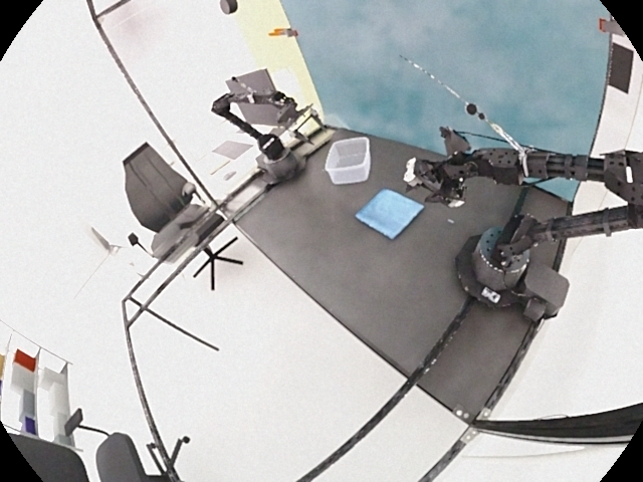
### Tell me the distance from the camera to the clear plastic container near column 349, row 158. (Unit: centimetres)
101.1

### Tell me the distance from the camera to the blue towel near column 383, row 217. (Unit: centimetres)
74.1

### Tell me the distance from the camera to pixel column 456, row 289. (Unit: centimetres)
53.6

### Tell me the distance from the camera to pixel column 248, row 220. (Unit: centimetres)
96.0

